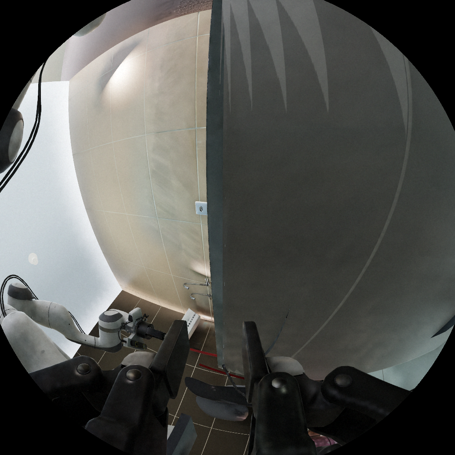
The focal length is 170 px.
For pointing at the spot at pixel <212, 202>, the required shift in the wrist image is up.
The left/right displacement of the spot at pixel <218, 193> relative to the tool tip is 2 millimetres right.
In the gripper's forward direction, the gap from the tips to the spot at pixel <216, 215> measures 17 millimetres.
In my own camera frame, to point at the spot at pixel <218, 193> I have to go up.
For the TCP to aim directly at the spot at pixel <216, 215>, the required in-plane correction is 1 millimetre right and 63 millimetres up.
